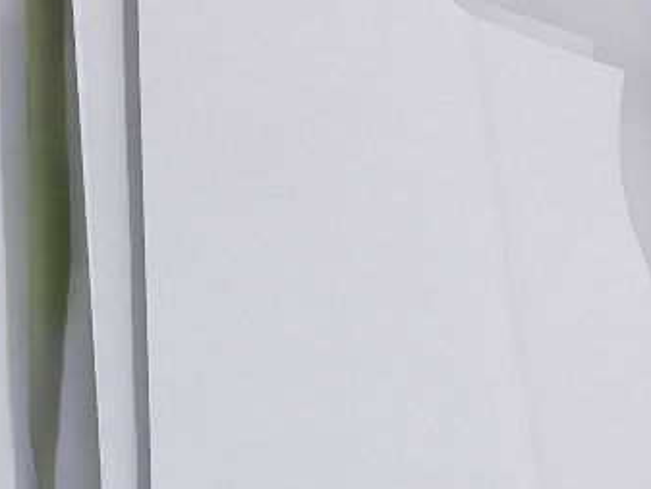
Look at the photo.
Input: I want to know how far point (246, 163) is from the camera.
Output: 22.6 cm.
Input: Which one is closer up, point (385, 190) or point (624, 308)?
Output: Point (385, 190).
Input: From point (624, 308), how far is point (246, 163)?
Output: 14.0 cm.
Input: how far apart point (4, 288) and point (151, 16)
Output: 4.8 cm.
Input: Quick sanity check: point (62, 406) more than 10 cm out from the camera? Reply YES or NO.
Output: YES.
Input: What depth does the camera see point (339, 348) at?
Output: 23.3 cm.
